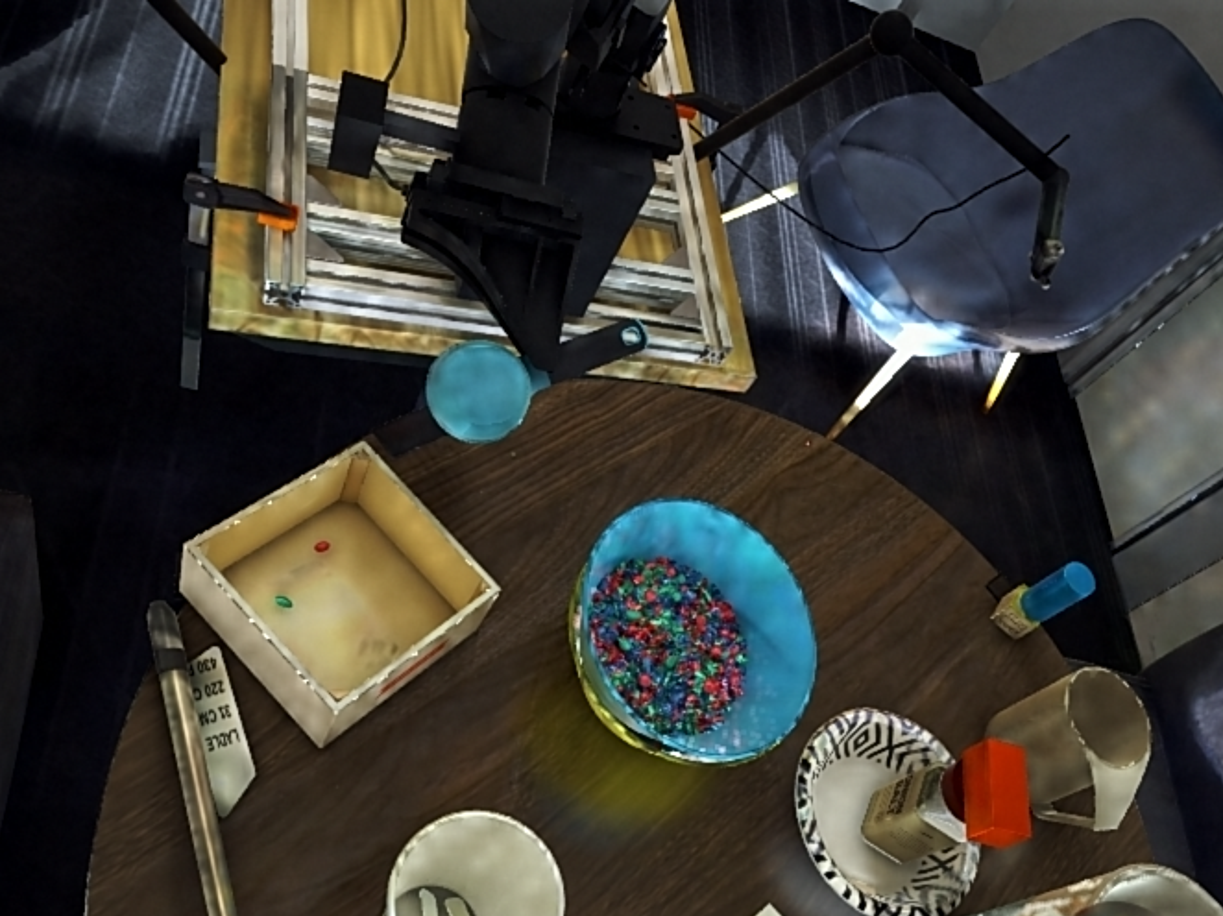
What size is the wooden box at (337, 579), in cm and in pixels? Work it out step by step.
Real size ≈ 14.3 cm
Edges: (244, 663), (422, 504)
Size in the image = √((422 − 244)² + (663 − 504)²) = 239 px
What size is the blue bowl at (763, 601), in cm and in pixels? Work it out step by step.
Real size ≈ 17.3 cm
Edges: (697, 500), (697, 756)
Size in the image = 756 − 500 = 256 px
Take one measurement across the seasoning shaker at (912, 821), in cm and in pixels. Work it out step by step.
Real size ≈ 5.5 cm
Edges: (897, 779), (925, 856)
Size in the image = √((925 − 897)² + (856 − 779)²) = 82 px
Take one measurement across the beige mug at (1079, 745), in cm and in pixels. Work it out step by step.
Real size ≈ 10.5 cm
Edges: (1043, 689), (1124, 814)
Size in the image = √((1124 − 1043)² + (814 − 689)²) = 149 px
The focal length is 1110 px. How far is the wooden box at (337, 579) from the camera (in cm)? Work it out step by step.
Distance = focal length × real size ÷ size in the image = 1110 × 14.3 ÷ 239 = 66.4 cm
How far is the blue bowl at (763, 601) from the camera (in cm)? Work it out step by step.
Distance = focal length × real size ÷ size in the image = 1110 × 17.3 ÷ 256 = 75.0 cm
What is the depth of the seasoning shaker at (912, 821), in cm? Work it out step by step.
Distance = focal length × real size ÷ size in the image = 1110 × 5.5 ÷ 82 = 74.5 cm
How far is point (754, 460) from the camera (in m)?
0.927
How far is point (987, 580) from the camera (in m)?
0.974
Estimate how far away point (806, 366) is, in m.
2.545
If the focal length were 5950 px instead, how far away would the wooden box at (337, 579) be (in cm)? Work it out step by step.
Distance = focal length × real size ÷ size in the image = 5950 × 14.3 ÷ 239 = 356.0 cm
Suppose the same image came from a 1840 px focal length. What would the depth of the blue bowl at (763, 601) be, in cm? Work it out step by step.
Distance = focal length × real size ÷ size in the image = 1840 × 17.3 ÷ 256 = 124.3 cm
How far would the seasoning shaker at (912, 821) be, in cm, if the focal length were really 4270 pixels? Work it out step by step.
Distance = focal length × real size ÷ size in the image = 4270 × 5.5 ÷ 82 = 286.4 cm
